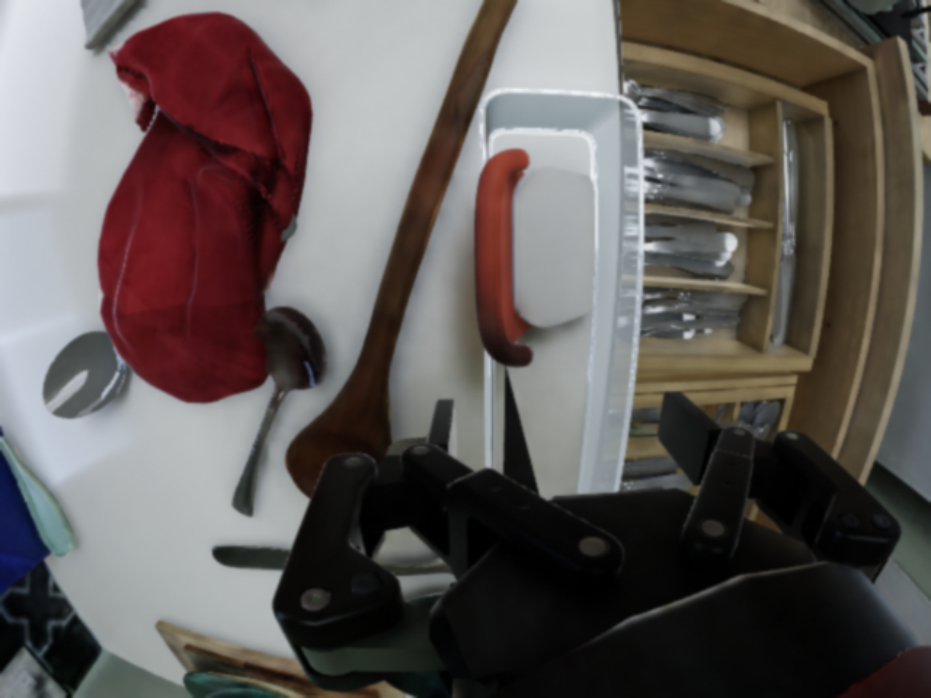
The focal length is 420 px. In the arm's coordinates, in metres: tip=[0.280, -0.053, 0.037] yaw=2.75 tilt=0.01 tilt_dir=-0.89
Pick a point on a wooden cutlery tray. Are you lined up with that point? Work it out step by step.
Wooden cutlery tray: pixel (797, 115)
Where the gripper would land: (541, 369)
Gap right in the image ≈ 0.321 m
Gap up in the image ≈ 0.217 m
Image right, in the arm's axes = (cos(yaw), sin(yaw)) = (cos(2.75), sin(2.75)) = (-0.924, 0.382)
Image up, in the arm's axes = (-sin(yaw), cos(yaw)) = (-0.382, -0.924)
Move = gap right × image right + gap up × image up = 0.321 × (-0.924, 0.382) + 0.217 × (-0.382, -0.924) = (-0.379, -0.078) m
Target = tip + move = (0.280, -0.053) + (-0.379, -0.078) = (-0.099, -0.131) m
Distance to move = √((-0.379)² + (-0.078)²) = 0.387 m
Lined up (within 0.02 m)? 0.387 ≥ 0.02, so no
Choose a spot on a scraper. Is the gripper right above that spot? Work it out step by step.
Scraper: pixel (552, 277)
Where the gripper would land: (541, 369)
Gap right in the image ≈ -0.001 m
Gap up in the image ≈ 0.050 m
Image right, in the arm's axes = (cos(yaw), sin(yaw)) = (cos(2.75), sin(2.75)) = (-0.924, 0.382)
Image up, in the arm's axes = (-sin(yaw), cos(yaw)) = (-0.382, -0.924)
Move = gap right × image right + gap up × image up = -0.001 × (-0.924, 0.382) + 0.050 × (-0.382, -0.924) = (-0.018, -0.047) m
Target = tip + move = (0.280, -0.053) + (-0.018, -0.047) = (0.262, -0.100) m
Distance to move = √((-0.018)² + (-0.047)²) = 0.050 m
Lined up (within 0.02 m)? 0.050 ≥ 0.02, so no
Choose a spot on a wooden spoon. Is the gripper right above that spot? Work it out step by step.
Wooden spoon: pixel (341, 426)
Where the gripper would land: (541, 369)
Gap right in the image ≈ -0.106 m
Gap up in the image ≈ -0.027 m
Image right, in the arm's axes = (cos(yaw), sin(yaw)) = (cos(2.75), sin(2.75)) = (-0.924, 0.382)
Image up, in the arm's axes = (-sin(yaw), cos(yaw)) = (-0.382, -0.924)
Move = gap right × image right + gap up × image up = -0.106 × (-0.924, 0.382) + (-0.027) × (-0.382, -0.924) = (0.108, -0.016) m
Target = tip + move = (0.280, -0.053) + (0.108, -0.016) = (0.388, -0.069) m
Distance to move = √(0.108² + (-0.016)²) = 0.109 m
Lined up (within 0.02 m)? 0.109 ≥ 0.02, so no
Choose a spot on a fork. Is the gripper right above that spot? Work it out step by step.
Fork: pixel (700, 252)
Where the gripper would land: (541, 369)
Gap right in the image ≈ 0.194 m
Gap up in the image ≈ 0.053 m
Image right, in the arm's axes = (cos(yaw), sin(yaw)) = (cos(2.75), sin(2.75)) = (-0.924, 0.382)
Image up, in the arm's axes = (-sin(yaw), cos(yaw)) = (-0.382, -0.924)
Move = gap right × image right + gap up × image up = 0.194 × (-0.924, 0.382) + 0.053 × (-0.382, -0.924) = (-0.200, 0.025) m
Target = tip + move = (0.280, -0.053) + (-0.200, 0.025) = (0.080, -0.028) m
Distance to move = √((-0.200)² + 0.025²) = 0.202 m
Lined up (within 0.02 m)? 0.202 ≥ 0.02, so no
